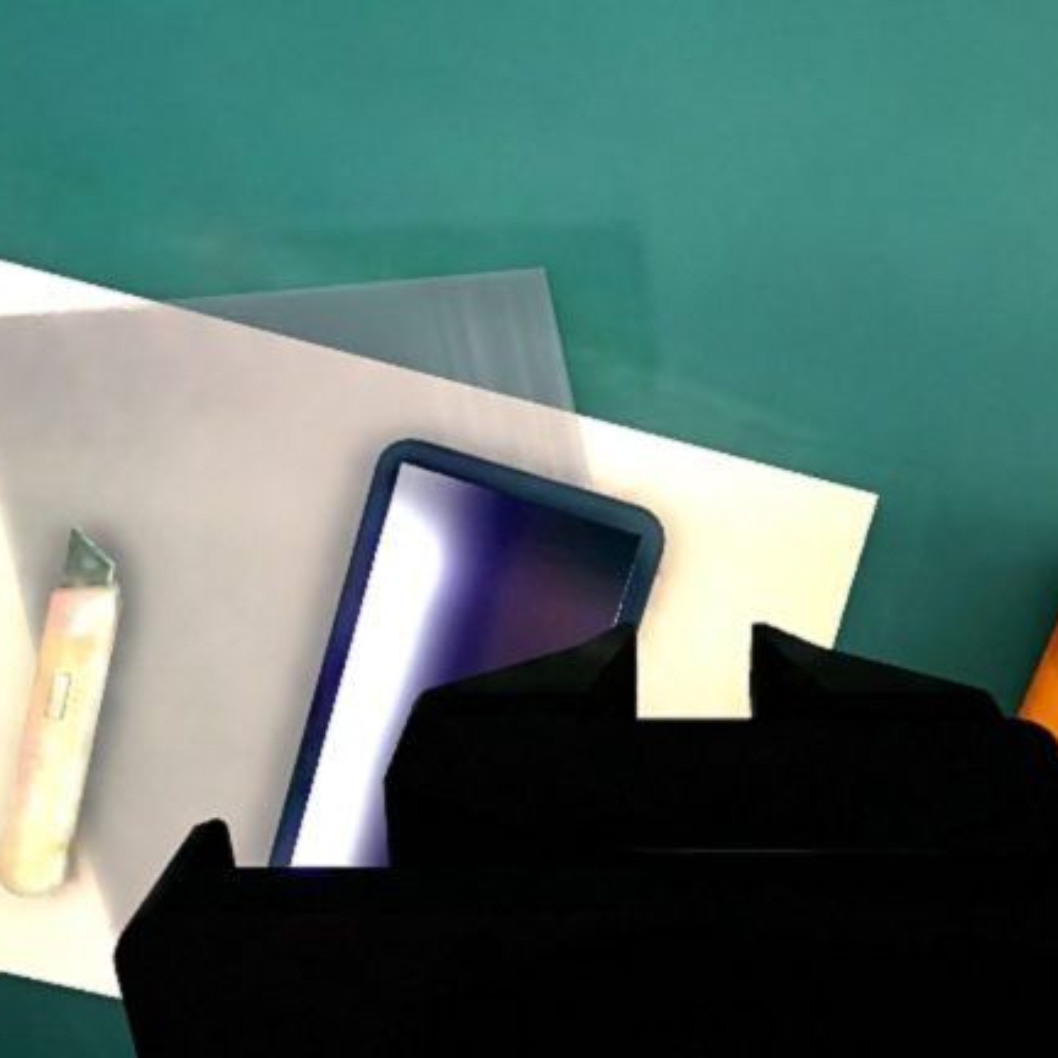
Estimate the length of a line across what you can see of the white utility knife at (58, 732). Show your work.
Real span: about 10.5 cm
Endpoints: (26, 896), (96, 546)
Apparent span = sqrt((96 - 26)^2 + (896 - 546)^2) = 357 px
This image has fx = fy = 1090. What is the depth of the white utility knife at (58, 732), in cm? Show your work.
Depth = focal length * real span / apparent span = 1090 * 10.5 / 357 = 32.1 cm
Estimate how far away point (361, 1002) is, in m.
0.09
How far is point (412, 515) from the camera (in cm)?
29.8
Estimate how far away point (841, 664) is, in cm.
14.1
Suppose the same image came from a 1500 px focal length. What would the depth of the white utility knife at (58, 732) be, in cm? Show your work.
Depth = focal length * real span / apparent span = 1500 * 10.5 / 357 = 44.1 cm
